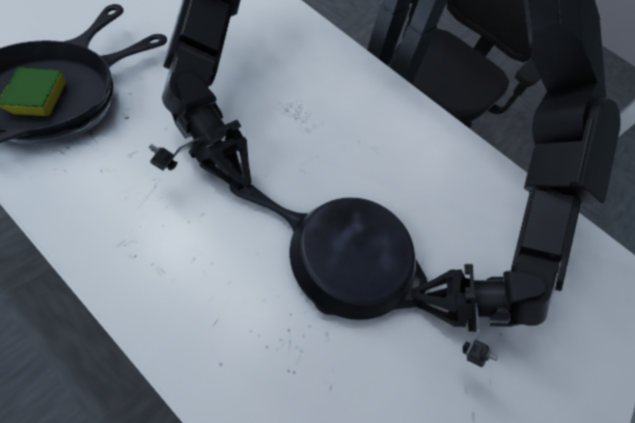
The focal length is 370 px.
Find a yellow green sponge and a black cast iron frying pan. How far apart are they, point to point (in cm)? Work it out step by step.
Yellow green sponge: pixel (26, 88), depth: about 62.6 cm
Black cast iron frying pan: pixel (334, 265), depth: about 58.4 cm
Difference in the image plane: about 59.6 cm
Depth difference = 62.6 - 58.4 = 4.2 cm
Distance = sqrt(difference in the image plane^2 + depth difference^2) = sqrt(59.6^2 + 4.2^2) = 59.7 cm
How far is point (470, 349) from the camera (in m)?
0.530
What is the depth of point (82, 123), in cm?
63.5
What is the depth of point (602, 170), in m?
0.591
